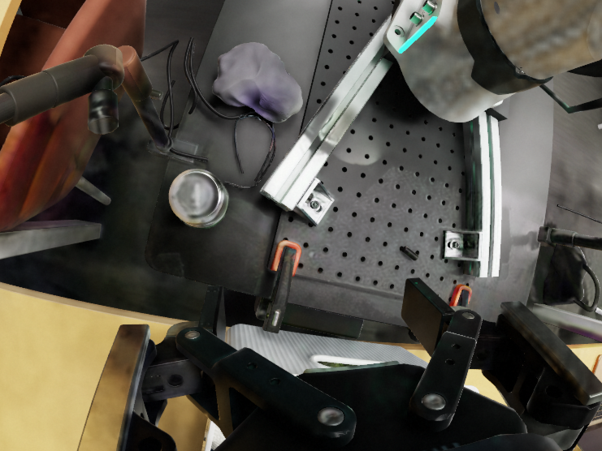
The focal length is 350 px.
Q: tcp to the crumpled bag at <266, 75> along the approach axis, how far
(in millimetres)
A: 256 millimetres
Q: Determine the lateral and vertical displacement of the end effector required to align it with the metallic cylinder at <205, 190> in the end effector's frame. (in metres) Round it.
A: 0.07 metres left, 0.02 metres up
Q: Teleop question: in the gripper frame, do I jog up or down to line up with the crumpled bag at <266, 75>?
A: up
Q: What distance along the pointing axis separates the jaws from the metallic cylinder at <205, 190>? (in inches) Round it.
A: 7 inches
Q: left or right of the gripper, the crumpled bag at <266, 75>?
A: left
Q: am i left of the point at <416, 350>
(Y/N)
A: Y
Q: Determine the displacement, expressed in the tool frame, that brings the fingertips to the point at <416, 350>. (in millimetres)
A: 211 millimetres right, 229 millimetres down, 241 millimetres forward
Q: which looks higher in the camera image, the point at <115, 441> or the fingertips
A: the fingertips
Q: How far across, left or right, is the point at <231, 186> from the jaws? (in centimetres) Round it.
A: 5 centimetres left
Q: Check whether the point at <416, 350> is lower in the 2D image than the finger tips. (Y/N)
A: Y
